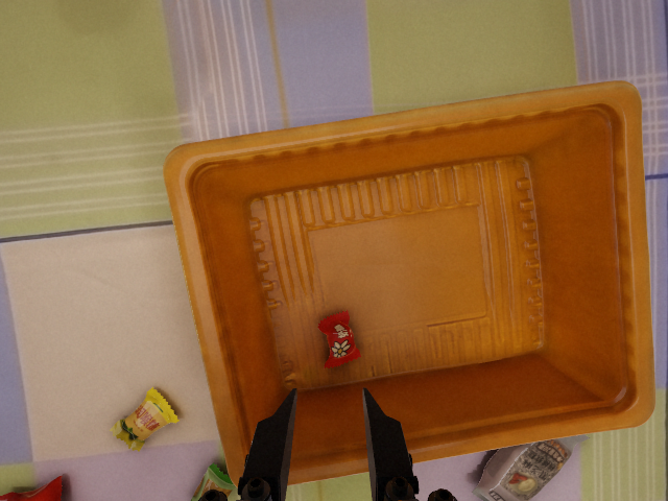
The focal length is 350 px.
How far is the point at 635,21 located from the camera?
24.8 cm

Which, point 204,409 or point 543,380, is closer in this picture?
point 543,380

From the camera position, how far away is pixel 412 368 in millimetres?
266

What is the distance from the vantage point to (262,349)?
0.804 feet

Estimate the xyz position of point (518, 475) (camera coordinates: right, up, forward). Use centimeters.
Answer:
(13.3, -16.3, 25.5)

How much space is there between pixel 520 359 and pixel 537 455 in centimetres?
6.7

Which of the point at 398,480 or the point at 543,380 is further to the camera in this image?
the point at 543,380

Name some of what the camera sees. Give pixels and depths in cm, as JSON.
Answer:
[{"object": "small red candy", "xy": [338, 352], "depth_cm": 24.3}, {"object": "yellow wrapped candy", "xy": [156, 409], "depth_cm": 25.6}]

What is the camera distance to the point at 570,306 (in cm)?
24.3

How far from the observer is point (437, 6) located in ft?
0.802

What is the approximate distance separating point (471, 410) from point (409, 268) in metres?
0.101

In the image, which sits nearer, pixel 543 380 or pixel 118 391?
pixel 543 380

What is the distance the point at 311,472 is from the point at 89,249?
21.4 centimetres

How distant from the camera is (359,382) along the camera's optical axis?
26.5 cm

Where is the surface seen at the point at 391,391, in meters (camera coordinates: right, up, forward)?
(0.041, -0.100, 0.250)

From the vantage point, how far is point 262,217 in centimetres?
24.9

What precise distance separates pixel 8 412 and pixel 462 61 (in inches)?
16.32

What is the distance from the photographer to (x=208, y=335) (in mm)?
197
